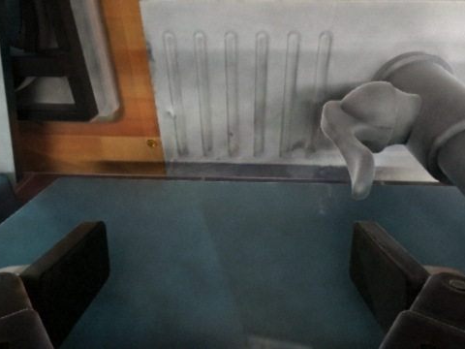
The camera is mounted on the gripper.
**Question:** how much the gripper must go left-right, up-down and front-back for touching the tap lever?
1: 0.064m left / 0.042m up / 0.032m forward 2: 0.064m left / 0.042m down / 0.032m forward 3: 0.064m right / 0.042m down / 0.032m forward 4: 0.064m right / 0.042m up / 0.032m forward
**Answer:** 4

